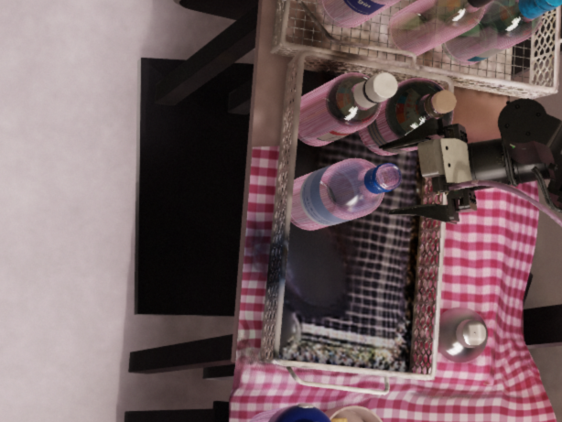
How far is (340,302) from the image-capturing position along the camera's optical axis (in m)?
2.53

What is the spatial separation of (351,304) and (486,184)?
1.531 ft

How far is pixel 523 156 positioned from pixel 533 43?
0.53 meters

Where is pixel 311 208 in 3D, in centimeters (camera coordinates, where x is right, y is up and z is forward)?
(3.9, 0.4, 240.4)

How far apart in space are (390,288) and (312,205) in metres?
0.22

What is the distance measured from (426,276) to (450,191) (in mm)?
343

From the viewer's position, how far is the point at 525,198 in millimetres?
2070

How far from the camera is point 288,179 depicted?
8.033 feet

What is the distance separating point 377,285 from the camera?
100.15 inches

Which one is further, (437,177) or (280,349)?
(280,349)

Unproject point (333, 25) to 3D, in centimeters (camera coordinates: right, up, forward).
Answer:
(7.2, 25.4, 256.2)

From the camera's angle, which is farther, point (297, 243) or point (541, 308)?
point (541, 308)

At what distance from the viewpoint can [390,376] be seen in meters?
2.45

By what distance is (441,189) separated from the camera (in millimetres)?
2156

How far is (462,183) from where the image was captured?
2.14 meters

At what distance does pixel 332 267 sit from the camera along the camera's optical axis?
8.293ft

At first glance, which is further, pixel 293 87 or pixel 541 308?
pixel 541 308
